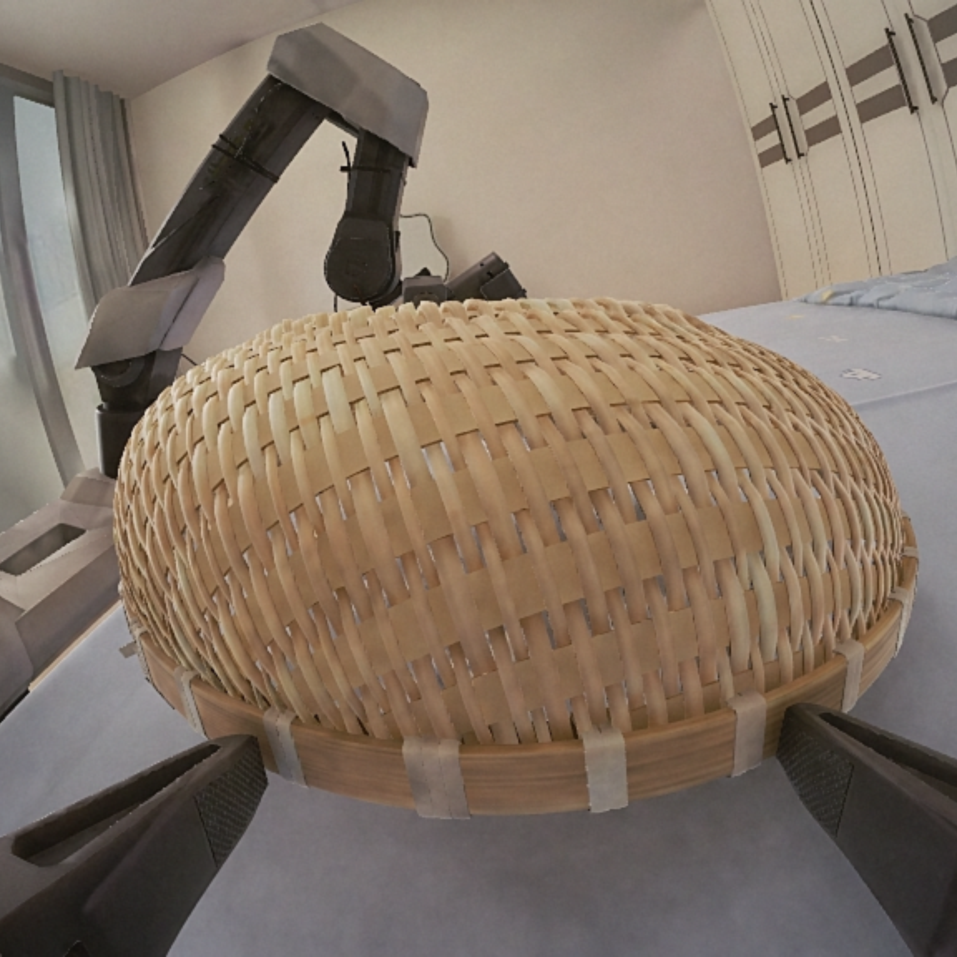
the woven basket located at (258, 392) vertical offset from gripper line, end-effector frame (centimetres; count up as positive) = +6
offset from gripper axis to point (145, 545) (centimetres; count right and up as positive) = -8, +3
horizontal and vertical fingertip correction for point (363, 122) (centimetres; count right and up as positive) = -11, +31
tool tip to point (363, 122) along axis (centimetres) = 30
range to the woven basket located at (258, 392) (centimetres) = 10
